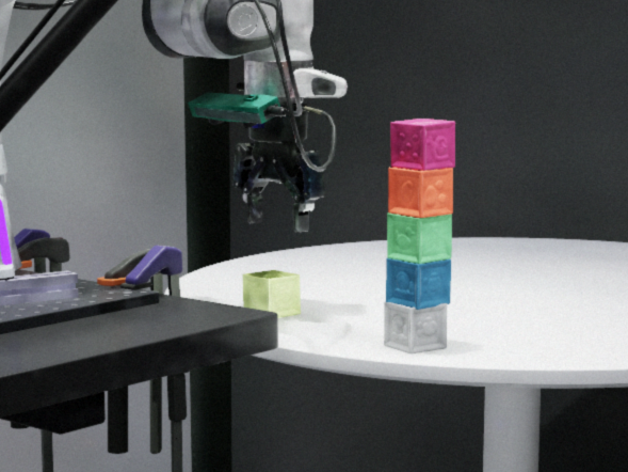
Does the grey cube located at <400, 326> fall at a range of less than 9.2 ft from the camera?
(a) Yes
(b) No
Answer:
a
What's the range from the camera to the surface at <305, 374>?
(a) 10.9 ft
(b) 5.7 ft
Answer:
a
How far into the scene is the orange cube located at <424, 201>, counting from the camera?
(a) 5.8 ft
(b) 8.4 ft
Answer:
a
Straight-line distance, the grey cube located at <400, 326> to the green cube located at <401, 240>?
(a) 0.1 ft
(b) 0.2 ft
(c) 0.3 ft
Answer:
c
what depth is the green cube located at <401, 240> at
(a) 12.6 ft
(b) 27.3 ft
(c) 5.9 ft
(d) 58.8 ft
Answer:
c
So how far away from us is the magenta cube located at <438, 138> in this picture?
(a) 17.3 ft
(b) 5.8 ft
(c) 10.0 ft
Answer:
b
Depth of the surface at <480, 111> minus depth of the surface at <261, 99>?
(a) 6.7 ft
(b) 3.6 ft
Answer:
b
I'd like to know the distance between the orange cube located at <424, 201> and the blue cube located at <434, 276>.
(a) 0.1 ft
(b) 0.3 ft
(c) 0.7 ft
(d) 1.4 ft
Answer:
b
